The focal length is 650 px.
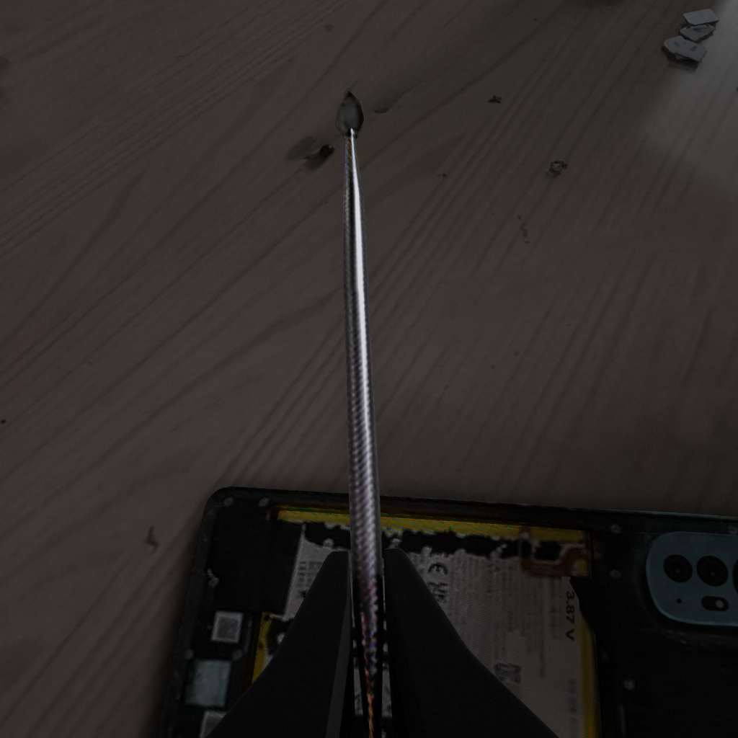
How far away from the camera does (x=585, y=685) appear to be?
0.516 ft

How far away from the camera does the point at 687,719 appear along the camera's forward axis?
152mm

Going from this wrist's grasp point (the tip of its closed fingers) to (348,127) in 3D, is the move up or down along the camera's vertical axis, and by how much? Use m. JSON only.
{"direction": "up", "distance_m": 0.095}

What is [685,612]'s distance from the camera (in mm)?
161

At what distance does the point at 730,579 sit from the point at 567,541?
0.040 meters

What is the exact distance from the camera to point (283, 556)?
7.02 inches

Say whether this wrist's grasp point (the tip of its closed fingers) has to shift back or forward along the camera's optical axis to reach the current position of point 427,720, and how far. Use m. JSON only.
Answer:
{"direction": "back", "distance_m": 0.048}

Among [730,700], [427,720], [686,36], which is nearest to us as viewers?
[427,720]

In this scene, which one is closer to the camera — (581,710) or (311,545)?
(581,710)

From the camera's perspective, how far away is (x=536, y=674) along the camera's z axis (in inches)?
6.28

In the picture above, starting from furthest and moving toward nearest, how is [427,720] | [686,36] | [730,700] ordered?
[686,36], [730,700], [427,720]

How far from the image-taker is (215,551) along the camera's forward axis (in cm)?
18.1

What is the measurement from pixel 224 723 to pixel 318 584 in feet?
0.102

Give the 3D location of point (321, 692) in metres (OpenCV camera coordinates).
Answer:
(-0.005, 0.033, 0.066)

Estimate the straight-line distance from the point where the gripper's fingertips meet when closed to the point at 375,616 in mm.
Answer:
7

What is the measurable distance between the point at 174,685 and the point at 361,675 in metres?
0.087

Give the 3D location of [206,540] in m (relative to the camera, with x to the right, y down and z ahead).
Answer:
(-0.046, 0.048, 0.183)

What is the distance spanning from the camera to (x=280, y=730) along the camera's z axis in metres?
0.061

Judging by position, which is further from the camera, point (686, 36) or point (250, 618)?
point (686, 36)

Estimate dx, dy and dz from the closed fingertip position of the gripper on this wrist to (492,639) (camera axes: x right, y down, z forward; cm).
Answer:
(3.1, 3.3, 5.5)

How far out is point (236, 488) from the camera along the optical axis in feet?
0.620

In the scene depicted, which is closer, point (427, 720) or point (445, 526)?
point (427, 720)

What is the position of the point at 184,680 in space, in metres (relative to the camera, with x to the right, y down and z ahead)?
(-0.047, 0.080, 0.166)

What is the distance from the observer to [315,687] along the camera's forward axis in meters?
0.067

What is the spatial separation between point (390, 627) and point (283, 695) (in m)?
0.027

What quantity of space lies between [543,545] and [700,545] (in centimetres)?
3.9
